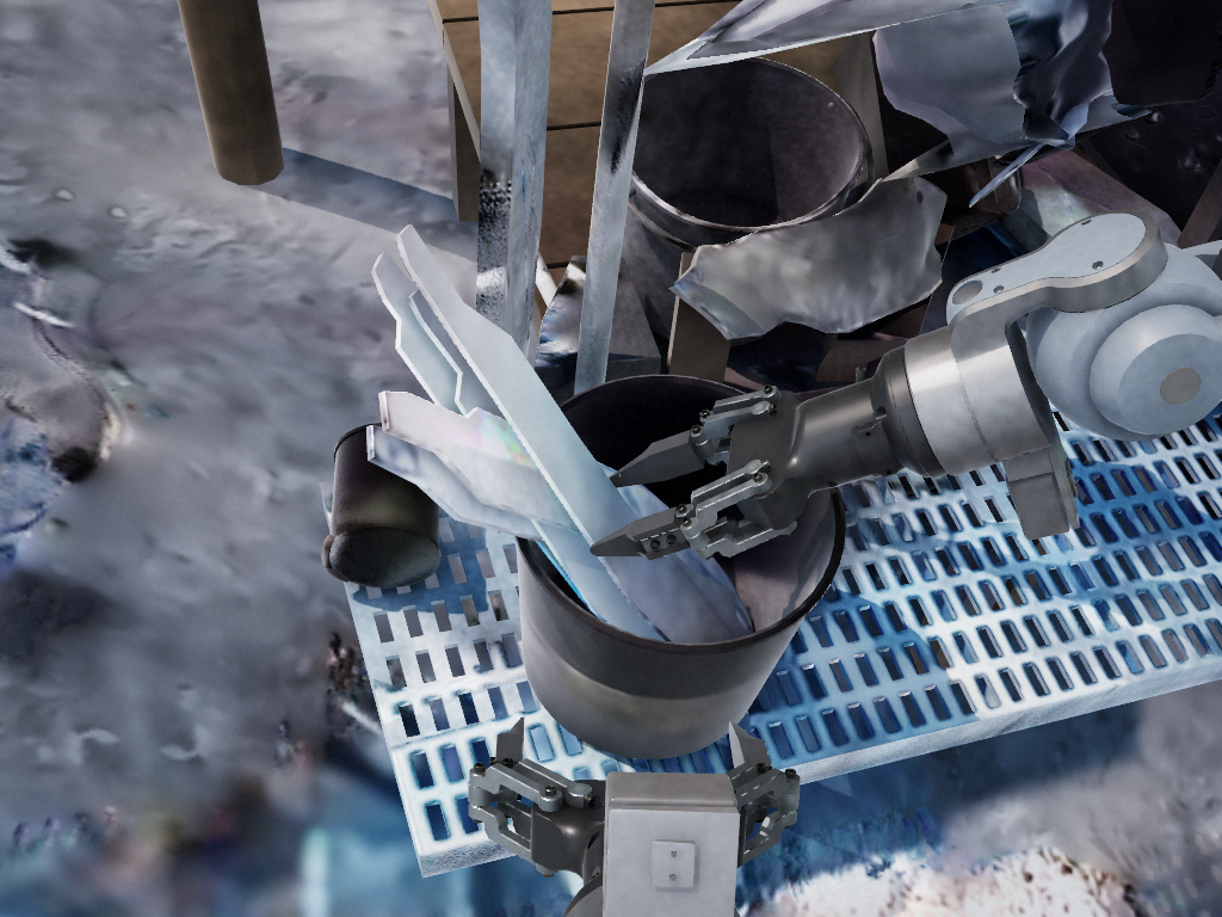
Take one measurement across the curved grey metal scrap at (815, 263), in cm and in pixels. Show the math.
True size ≈ 9.3 cm
Endpoints: (801, 224), (842, 333)
Size in pixels = √((842 - 801)² + (333 - 224)²) = 116 px
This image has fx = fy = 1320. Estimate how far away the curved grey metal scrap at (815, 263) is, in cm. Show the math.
Depth = focal length · true size / size in pixels = 1320 · 9.3 / 116 = 105.8 cm
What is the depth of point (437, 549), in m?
0.898
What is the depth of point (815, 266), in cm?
99.0
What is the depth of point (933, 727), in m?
0.911
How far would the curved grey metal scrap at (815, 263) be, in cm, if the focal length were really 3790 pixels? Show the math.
Depth = focal length · true size / size in pixels = 3790 · 9.3 / 116 = 303.9 cm
